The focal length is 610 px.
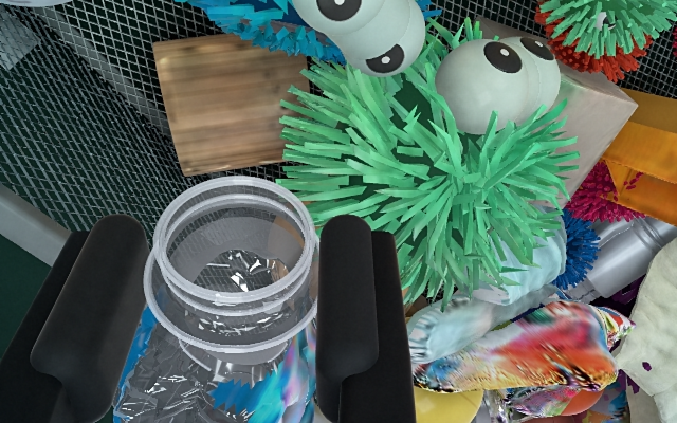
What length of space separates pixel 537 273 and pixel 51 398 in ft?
0.660

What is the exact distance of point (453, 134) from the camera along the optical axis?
6.43 inches

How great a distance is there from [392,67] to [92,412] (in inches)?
4.43

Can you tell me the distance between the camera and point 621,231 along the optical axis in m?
0.304

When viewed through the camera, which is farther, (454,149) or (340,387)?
(454,149)

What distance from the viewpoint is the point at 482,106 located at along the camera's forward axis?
0.528 feet

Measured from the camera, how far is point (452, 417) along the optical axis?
27.1cm

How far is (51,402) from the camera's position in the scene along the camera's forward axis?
8.1cm

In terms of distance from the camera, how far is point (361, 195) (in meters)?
0.182

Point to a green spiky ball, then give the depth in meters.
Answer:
[409,182], 0.174 meters

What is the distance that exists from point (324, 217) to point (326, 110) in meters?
0.031

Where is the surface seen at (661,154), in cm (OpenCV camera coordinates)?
(12.1, -2.1, 23.0)

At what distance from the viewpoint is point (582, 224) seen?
0.296 m

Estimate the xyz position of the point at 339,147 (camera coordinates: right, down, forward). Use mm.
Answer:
(0, -18, 175)

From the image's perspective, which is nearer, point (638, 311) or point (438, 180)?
point (438, 180)

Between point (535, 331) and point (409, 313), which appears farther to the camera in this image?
point (409, 313)

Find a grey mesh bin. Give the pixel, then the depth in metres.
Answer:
(50,235), 0.174 metres

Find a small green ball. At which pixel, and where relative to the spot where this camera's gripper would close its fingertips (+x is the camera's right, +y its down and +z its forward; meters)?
[607, 26], offset (0.099, -0.060, 0.067)

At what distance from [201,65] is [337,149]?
70 mm

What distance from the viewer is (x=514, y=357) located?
0.249 meters
